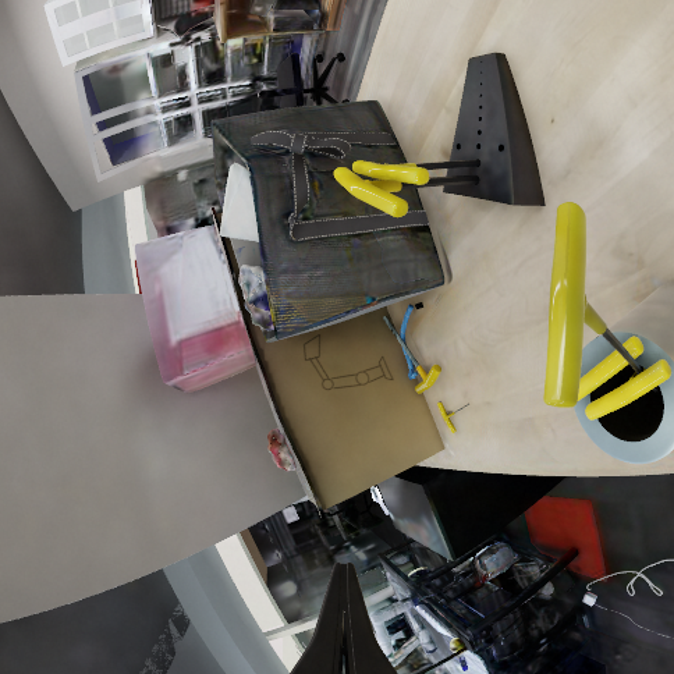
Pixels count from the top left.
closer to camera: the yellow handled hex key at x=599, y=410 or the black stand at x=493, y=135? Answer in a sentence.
It's the yellow handled hex key.
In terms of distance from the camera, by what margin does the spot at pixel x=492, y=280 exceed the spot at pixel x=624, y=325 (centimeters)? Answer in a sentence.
Depth difference is 29.8cm.
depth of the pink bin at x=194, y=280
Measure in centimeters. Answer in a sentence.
I'd say 87.0cm.
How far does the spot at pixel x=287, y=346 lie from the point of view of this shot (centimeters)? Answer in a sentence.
The camera is 76.8cm from the spot at pixel x=287, y=346.
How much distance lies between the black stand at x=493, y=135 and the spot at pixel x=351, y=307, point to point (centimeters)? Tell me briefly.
Just about 32.3cm.
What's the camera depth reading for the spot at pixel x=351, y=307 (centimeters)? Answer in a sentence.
The spot at pixel x=351, y=307 sits about 53.7cm away.
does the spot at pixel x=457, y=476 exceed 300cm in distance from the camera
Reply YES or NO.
NO.
